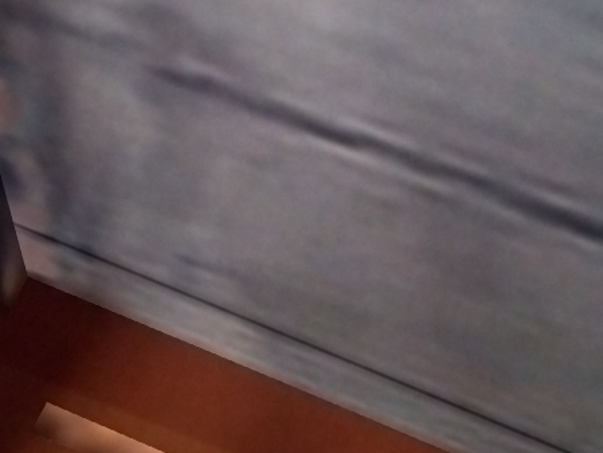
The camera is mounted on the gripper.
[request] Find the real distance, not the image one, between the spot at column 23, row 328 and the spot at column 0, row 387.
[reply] about 9 mm
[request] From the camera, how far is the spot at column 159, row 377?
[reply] about 203 mm
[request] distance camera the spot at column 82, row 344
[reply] about 205 mm
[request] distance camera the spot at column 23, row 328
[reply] about 206 mm
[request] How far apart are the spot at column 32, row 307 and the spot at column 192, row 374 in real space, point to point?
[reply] about 25 mm
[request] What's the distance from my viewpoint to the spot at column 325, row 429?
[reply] about 201 mm
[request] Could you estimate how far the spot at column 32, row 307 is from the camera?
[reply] about 207 mm
